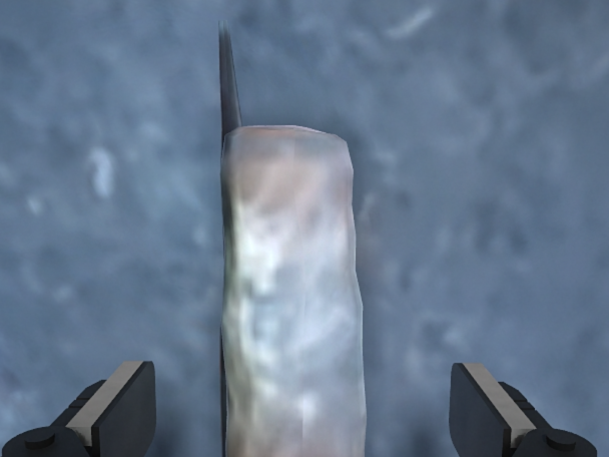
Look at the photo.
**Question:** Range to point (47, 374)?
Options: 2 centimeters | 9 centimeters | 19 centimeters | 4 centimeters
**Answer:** 19 centimeters

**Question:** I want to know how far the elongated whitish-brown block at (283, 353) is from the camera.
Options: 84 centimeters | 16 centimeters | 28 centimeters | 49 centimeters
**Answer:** 16 centimeters

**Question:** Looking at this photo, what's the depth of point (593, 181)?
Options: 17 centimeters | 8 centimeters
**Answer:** 17 centimeters

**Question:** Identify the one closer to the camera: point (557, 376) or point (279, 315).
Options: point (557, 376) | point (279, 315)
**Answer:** point (279, 315)

